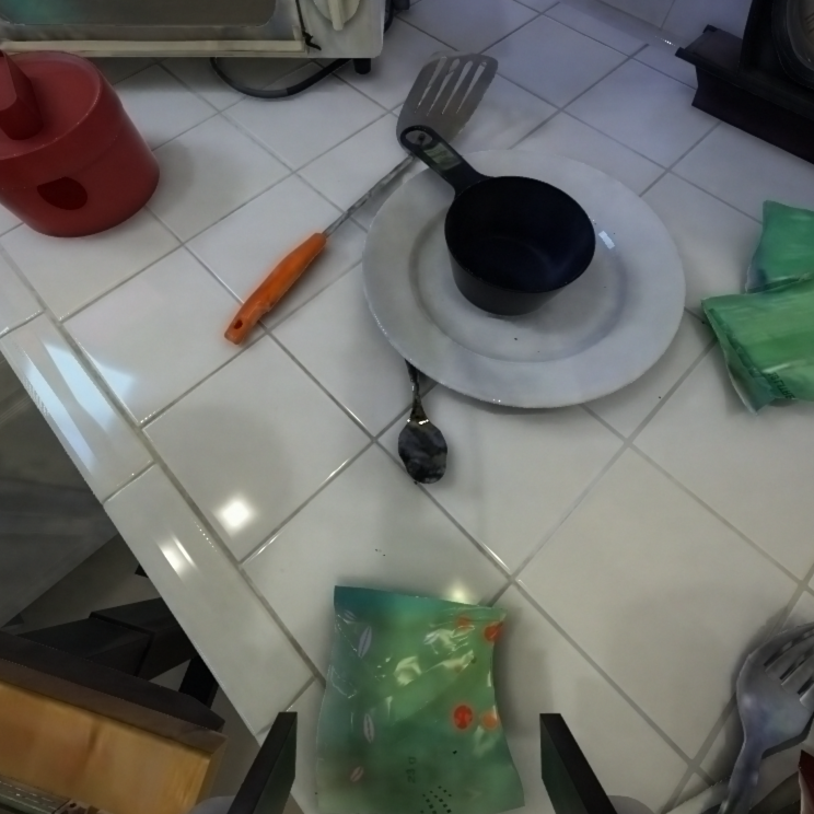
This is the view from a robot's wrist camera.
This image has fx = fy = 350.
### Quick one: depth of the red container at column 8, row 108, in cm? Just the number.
22.1

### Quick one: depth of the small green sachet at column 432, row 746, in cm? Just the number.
15.2

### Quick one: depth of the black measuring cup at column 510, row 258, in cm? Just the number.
25.5

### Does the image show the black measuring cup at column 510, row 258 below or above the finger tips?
above

